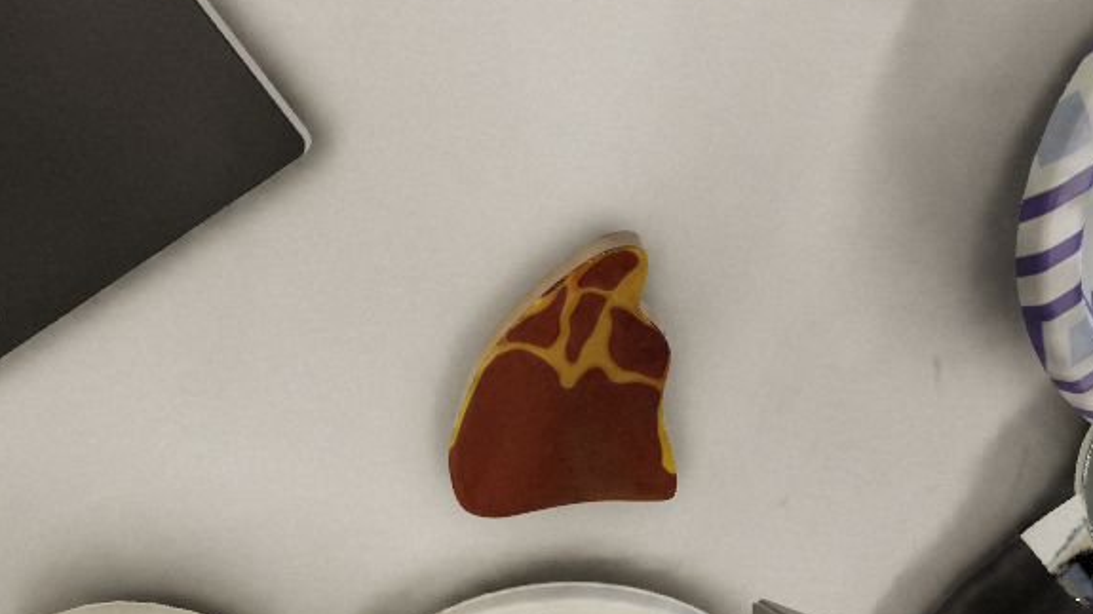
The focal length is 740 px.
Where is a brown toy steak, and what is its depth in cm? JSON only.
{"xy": [573, 411], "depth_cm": 20.3}
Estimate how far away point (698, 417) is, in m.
0.217
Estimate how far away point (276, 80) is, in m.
0.184
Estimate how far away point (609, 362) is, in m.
0.198
